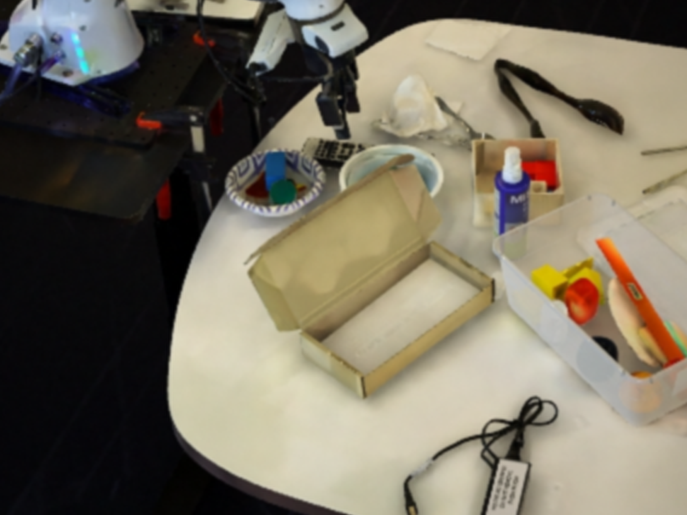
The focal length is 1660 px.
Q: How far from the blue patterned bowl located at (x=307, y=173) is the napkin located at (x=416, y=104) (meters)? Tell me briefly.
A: Approximately 0.22 m.
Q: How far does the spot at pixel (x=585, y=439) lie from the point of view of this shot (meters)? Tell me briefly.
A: 2.16 m or so.
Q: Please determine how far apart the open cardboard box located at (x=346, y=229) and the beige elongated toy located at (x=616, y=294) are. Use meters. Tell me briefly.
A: Estimated: 0.38 m.
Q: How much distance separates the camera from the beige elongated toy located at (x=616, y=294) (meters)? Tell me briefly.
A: It's about 2.28 m away.
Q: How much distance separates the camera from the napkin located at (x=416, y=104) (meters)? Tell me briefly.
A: 2.64 m from the camera.
